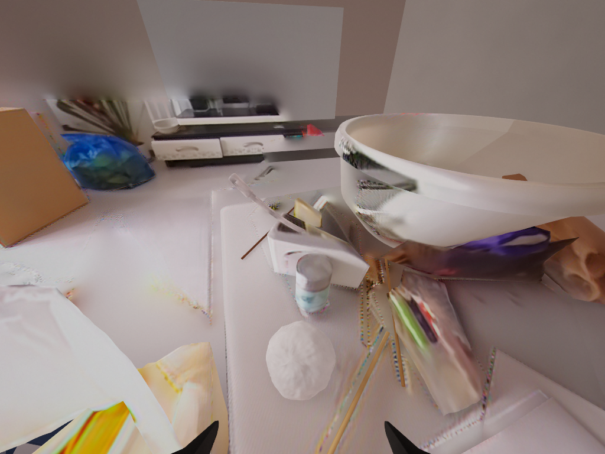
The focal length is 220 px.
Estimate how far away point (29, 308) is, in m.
0.25
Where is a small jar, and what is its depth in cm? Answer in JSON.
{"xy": [316, 297], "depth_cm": 27.6}
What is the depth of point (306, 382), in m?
0.19
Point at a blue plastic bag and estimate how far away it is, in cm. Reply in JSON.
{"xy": [122, 166], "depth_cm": 148.4}
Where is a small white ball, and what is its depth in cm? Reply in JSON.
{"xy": [306, 375], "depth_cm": 19.0}
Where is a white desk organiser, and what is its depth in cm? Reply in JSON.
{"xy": [285, 250], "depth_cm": 31.8}
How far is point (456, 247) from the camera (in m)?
0.31
